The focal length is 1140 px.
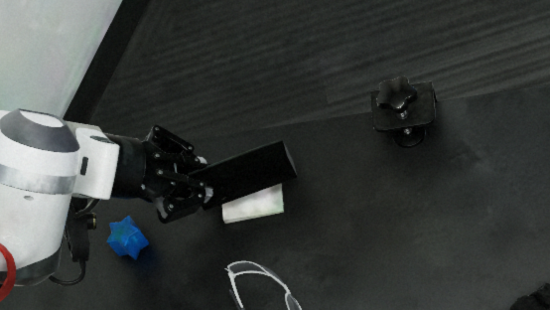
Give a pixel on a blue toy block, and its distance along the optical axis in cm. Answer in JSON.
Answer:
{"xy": [127, 231], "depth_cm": 144.0}

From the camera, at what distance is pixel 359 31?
262.4 cm

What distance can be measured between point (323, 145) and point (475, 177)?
0.661 ft

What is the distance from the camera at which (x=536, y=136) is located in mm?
1396

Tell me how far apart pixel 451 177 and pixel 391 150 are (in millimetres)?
86

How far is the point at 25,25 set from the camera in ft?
7.888

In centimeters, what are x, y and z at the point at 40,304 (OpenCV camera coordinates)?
(-30.4, 19.4, 146.5)

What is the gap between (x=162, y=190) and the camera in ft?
4.443

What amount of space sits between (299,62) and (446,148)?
1232mm

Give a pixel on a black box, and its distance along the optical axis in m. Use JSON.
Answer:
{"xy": [263, 161], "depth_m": 1.392}

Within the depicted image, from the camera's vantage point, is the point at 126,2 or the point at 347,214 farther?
the point at 126,2

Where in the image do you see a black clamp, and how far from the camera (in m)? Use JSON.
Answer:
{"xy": [399, 112], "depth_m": 1.369}

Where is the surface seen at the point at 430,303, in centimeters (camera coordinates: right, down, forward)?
(17.6, 16.9, 131.8)

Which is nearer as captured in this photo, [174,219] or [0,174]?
[0,174]

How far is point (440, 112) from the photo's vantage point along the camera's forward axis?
4.763ft

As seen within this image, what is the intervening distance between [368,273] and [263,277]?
130 mm

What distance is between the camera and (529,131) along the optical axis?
1.402m

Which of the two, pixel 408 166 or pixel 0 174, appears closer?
pixel 0 174

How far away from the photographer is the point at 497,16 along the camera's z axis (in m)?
2.541

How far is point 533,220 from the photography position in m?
1.339
